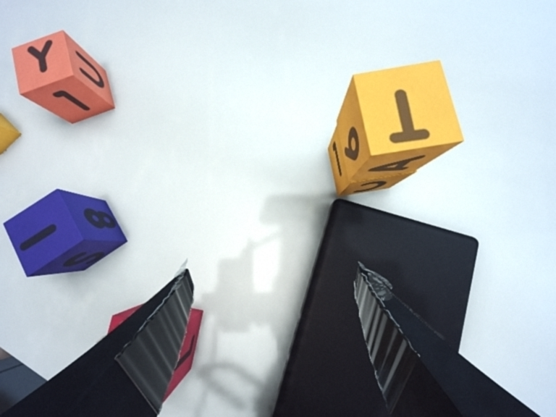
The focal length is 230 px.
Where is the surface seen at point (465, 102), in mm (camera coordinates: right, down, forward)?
(184, -104, 228)

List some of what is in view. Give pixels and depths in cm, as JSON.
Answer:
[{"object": "yellow letter block", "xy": [419, 119], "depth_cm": 12.5}, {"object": "orange letter block", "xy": [49, 69], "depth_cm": 20.2}]

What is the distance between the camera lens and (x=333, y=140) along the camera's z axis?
0.201 m

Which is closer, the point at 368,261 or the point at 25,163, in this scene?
the point at 368,261

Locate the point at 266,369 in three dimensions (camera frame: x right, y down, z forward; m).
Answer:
(-0.010, 0.138, 0.199)

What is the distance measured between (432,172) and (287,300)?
0.590ft

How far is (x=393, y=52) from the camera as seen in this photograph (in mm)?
241

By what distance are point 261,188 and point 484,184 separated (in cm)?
20.7

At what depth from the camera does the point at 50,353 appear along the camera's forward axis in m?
0.212

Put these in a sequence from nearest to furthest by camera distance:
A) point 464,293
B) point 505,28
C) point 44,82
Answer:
1. point 464,293
2. point 44,82
3. point 505,28

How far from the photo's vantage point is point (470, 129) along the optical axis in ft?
0.733

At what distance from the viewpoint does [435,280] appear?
181mm

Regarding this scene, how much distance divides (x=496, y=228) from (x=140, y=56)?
398mm

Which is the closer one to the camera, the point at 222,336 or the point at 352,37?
the point at 222,336

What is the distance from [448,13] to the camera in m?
0.245

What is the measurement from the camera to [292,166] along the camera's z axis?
22.7 cm

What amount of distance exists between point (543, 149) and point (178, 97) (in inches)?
14.17

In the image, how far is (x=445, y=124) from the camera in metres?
0.124
